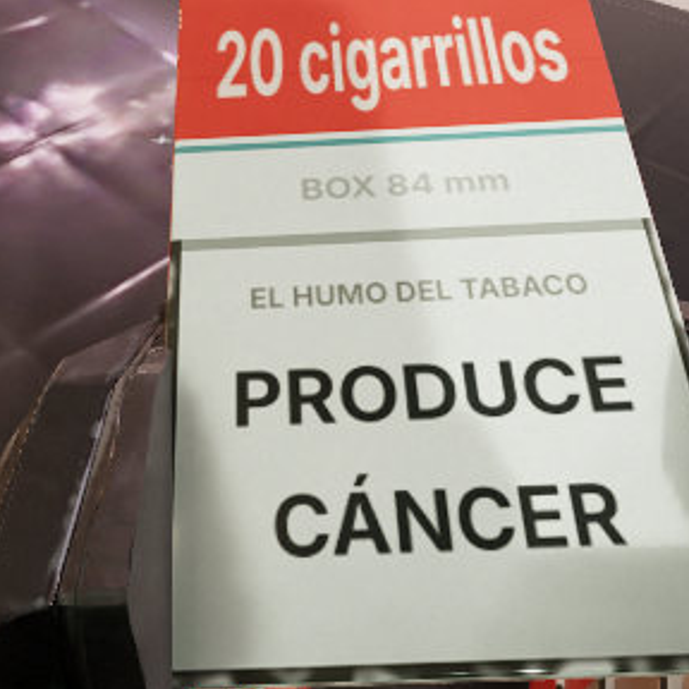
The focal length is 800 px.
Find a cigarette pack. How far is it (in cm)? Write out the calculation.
Position in the image: (395, 357)
Edges: (167, 321), (676, 304)
Apparent span = √((676 - 167)² + (321 - 304)²) = 509 px
Real span ≈ 5.4 cm
Depth = focal length · real span / apparent span = 800 · 5.4 / 509 = 8.5 cm
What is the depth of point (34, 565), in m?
0.056
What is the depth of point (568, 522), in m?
0.075
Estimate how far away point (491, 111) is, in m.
0.098
